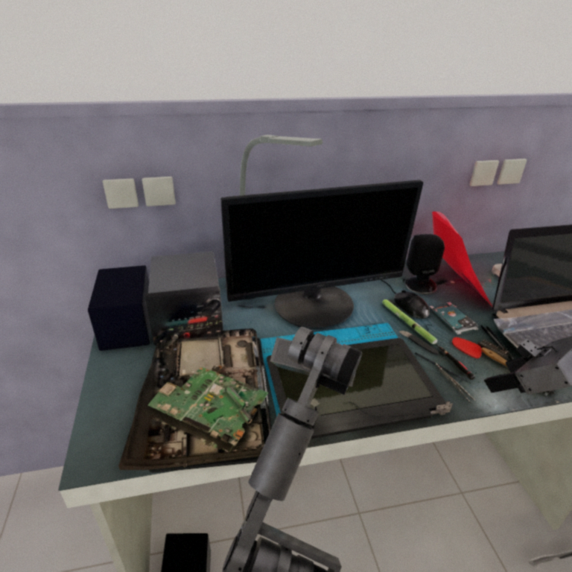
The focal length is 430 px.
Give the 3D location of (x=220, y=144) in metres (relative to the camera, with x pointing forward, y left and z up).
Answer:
(1.165, 0.175, 0.380)

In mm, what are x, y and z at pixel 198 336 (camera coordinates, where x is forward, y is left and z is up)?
(1126, 227, -130)

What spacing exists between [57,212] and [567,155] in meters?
1.571

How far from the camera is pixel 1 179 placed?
1098 mm

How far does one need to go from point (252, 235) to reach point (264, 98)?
37.8 cm

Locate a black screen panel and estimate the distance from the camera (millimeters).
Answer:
(339, 415), 924 millimeters

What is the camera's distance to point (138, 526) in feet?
4.327

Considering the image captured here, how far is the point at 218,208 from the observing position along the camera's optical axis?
4.143ft

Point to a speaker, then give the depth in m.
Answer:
[426,262], 1.258 m

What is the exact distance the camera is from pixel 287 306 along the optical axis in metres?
1.245

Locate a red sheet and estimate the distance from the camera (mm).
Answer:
(450, 252), 1336 mm

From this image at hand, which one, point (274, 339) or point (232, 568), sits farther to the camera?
point (274, 339)

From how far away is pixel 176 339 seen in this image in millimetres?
1092

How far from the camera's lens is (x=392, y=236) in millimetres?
1167

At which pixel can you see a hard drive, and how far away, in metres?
(444,312), 1.245 metres

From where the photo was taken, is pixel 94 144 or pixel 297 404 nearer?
pixel 297 404

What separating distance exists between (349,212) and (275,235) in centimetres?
19.6

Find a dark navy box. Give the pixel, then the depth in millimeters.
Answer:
(121,297), 1065 millimeters

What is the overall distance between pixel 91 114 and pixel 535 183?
1366 millimetres

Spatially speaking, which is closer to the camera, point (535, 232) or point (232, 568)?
point (232, 568)

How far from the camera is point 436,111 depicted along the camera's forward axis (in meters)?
1.241

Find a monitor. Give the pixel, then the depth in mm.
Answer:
(278,261), 1119 mm

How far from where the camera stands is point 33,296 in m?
1.293
